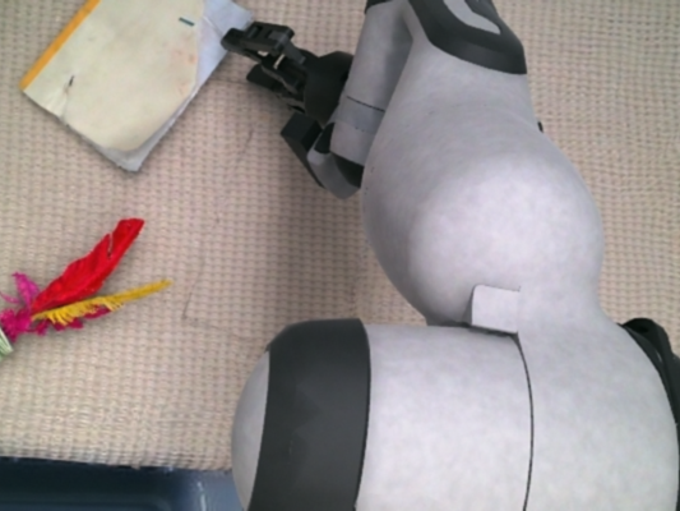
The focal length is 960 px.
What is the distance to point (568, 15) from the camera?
1.087m

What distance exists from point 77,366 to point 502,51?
0.579 metres

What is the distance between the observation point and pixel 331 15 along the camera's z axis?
3.414ft

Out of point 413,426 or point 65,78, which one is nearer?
point 413,426

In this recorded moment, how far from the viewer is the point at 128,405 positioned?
0.953 metres

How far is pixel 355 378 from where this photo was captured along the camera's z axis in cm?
36.9

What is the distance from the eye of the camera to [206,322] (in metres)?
0.976

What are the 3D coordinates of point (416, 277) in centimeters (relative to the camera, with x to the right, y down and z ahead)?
(3.4, 1.0, 42.7)

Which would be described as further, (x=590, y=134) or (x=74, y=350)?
(x=590, y=134)

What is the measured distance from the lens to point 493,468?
0.363m

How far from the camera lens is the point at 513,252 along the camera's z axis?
1.334 feet

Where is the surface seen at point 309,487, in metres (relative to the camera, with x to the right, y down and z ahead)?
(-0.011, 0.087, 0.360)

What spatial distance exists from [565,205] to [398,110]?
14.7 cm

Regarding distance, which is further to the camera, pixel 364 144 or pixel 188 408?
pixel 188 408

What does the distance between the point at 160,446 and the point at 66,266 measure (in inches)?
7.92

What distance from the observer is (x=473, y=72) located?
21.20 inches

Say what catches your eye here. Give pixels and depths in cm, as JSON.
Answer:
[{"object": "feathered shuttlecock", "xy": [73, 285], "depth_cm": 92.2}]

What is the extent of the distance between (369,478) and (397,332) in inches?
2.55
